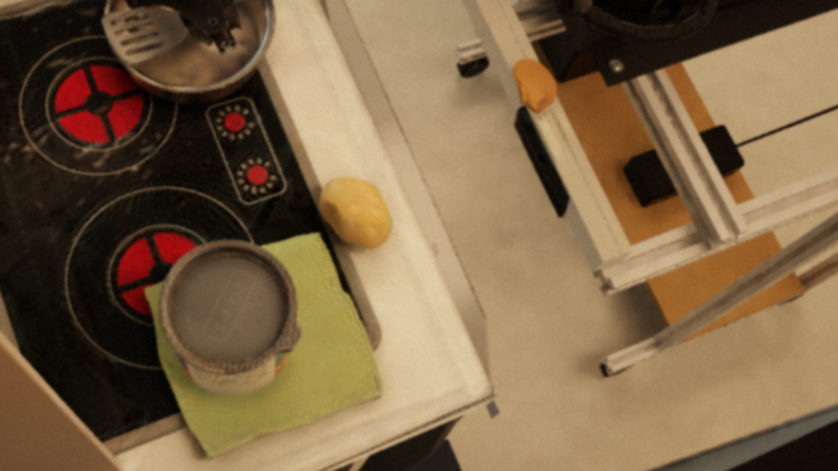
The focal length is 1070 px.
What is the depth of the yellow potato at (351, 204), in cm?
61.1
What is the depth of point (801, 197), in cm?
65.9
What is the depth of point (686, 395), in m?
1.347
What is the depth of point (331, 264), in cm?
61.1
